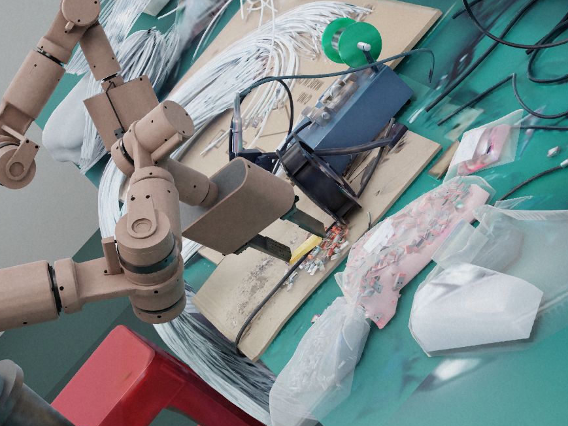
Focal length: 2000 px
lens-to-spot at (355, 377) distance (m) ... 2.59
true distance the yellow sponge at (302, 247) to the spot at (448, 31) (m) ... 0.49
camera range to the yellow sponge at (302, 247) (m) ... 2.84
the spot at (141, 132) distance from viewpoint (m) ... 2.58
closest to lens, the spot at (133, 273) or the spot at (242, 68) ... spot at (133, 273)
